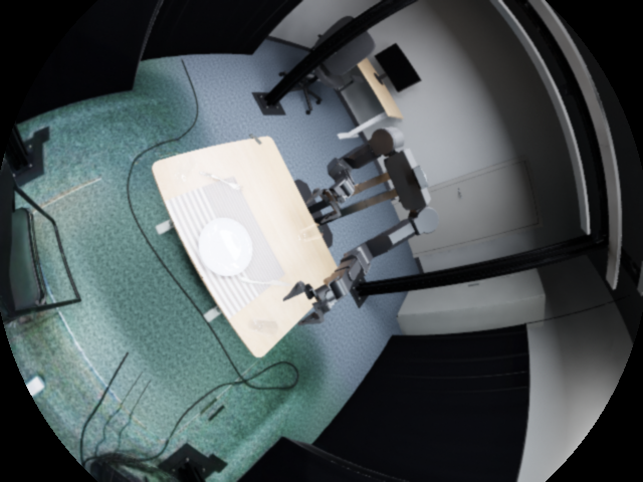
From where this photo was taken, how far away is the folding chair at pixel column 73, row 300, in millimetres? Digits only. 607
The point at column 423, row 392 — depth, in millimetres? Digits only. 1597
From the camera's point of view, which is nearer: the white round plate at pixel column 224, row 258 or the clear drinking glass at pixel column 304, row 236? white round plate
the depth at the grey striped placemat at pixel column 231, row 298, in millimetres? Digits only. 716
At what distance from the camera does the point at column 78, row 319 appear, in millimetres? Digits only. 661
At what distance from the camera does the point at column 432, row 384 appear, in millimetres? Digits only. 1639
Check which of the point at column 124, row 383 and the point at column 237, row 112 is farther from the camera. point at column 237, row 112
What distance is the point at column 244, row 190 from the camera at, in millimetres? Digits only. 851
